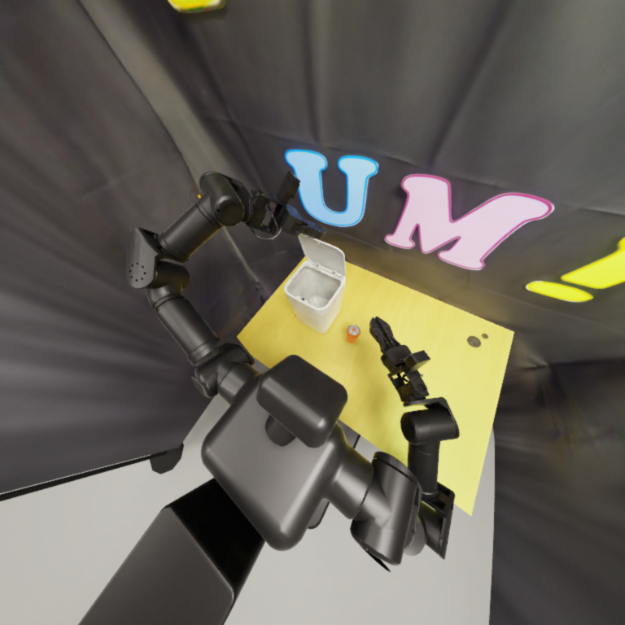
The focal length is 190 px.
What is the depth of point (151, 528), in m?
0.26
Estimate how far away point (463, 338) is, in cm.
92.6
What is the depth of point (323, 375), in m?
0.36
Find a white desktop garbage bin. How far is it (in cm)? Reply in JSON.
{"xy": [314, 302], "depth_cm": 109.4}
